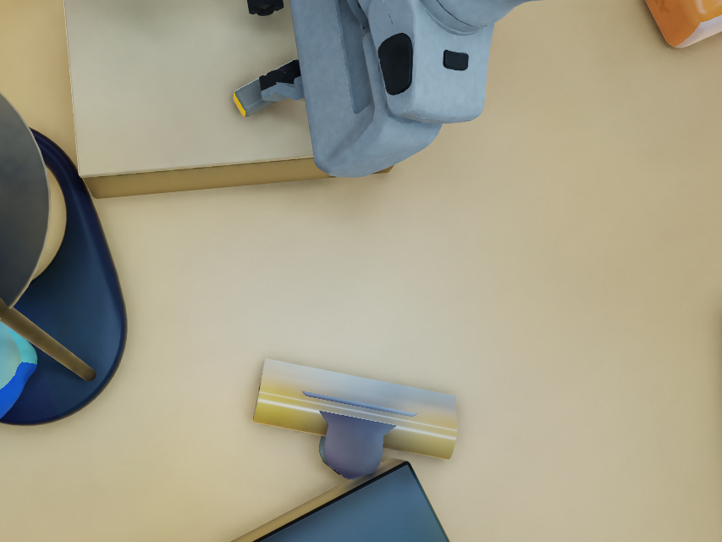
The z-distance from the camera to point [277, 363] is 87.0 cm.
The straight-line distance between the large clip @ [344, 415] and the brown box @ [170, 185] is 20.9 cm.
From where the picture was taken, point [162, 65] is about 80.6 cm away.
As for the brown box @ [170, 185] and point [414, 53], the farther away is the brown box @ [170, 185].
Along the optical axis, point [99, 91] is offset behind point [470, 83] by 13.1 cm.
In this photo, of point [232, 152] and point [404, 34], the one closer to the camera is point [404, 34].
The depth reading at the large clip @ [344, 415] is 84.5 cm.
